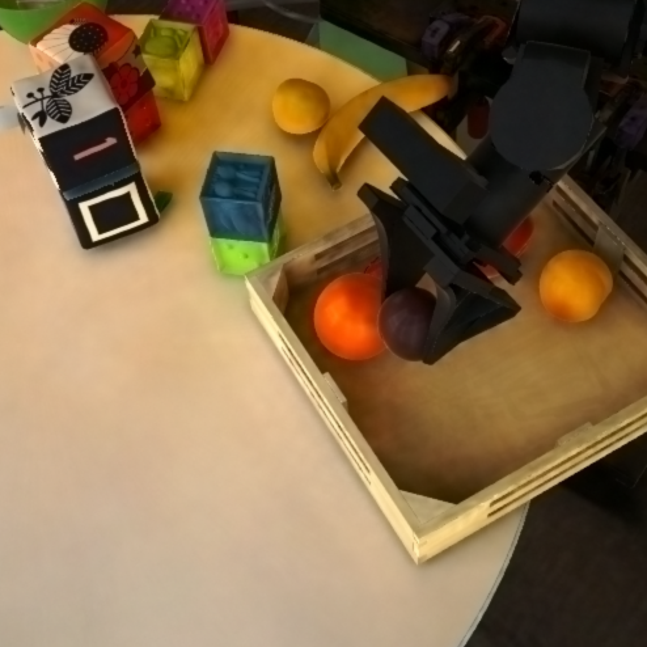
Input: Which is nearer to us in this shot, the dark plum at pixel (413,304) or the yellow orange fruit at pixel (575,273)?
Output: dark plum
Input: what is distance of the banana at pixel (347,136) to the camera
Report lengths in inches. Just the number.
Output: 36.9
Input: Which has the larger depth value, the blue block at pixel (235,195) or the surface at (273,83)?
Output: surface at (273,83)
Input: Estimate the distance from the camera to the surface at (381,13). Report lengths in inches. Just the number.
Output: 44.4
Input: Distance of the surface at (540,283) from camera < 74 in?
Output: yes
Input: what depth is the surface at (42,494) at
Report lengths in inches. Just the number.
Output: 30.8
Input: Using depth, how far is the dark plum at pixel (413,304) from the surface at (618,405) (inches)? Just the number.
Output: 8.8
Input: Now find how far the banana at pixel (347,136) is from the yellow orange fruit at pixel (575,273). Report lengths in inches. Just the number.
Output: 10.9
